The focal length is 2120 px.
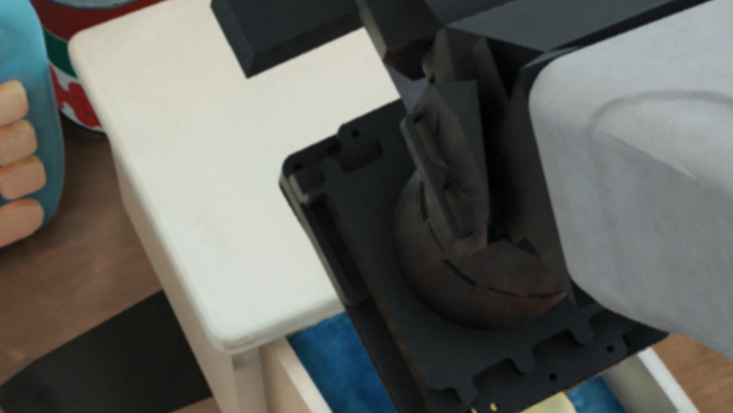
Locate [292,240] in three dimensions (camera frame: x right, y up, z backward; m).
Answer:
(-0.025, -0.012, -0.723)

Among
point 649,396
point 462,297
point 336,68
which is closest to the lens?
point 462,297

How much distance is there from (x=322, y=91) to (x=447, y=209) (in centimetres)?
27.7

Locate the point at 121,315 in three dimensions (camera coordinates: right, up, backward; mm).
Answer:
(-96, -43, -828)

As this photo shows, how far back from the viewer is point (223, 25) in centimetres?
62.6

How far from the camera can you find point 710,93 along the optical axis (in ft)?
1.322

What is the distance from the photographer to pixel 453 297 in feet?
1.971

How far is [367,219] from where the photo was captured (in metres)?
0.631

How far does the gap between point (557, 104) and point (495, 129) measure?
4.3 centimetres

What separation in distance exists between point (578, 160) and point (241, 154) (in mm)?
330

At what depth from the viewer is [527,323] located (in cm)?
63.1

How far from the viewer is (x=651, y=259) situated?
0.421 m

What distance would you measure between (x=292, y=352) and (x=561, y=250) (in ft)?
0.899

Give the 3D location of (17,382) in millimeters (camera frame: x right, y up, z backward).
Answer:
(-133, -67, -812)

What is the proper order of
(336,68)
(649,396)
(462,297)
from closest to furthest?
(462,297) → (649,396) → (336,68)

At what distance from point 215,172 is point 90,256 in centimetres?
12.3

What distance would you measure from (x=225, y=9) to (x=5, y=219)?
9.35 inches

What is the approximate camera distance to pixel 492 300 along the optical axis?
1.923ft

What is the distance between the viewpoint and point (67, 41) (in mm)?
835

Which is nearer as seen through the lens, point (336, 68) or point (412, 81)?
point (412, 81)

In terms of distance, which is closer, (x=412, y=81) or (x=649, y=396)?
(x=412, y=81)

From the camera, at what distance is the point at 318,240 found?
645 millimetres
